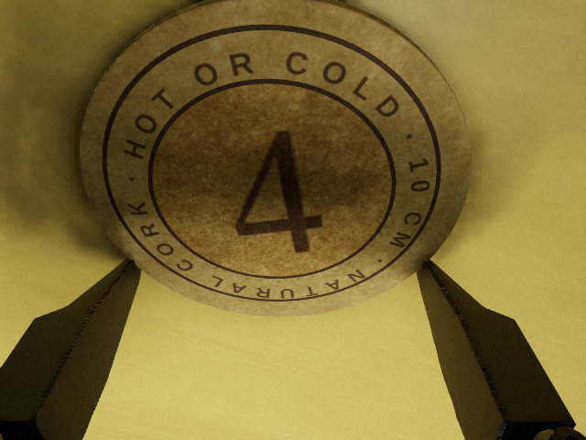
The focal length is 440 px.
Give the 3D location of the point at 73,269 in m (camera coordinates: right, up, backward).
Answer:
(-0.070, -0.016, -0.139)

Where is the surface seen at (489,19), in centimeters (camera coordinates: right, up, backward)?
(4.0, 4.1, -9.0)

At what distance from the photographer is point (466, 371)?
9.7 cm

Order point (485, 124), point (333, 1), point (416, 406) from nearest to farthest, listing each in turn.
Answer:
point (333, 1) → point (485, 124) → point (416, 406)

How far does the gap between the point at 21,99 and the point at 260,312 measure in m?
0.090

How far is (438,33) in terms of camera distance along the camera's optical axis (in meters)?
0.092

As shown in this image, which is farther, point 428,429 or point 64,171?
point 428,429

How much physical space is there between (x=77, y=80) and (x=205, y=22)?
0.035 metres

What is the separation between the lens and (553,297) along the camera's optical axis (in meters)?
0.148

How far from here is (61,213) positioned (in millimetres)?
124

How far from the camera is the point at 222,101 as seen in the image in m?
0.097

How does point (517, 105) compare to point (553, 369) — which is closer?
point (517, 105)

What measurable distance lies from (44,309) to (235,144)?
10.1cm

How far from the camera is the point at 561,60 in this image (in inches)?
3.76

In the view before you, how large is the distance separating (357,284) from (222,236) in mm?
45

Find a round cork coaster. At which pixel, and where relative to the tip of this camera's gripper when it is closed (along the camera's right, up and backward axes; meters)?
[286,110], offset (0.003, 0.035, 0.042)

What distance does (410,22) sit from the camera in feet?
0.296

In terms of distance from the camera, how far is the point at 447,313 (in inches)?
4.29
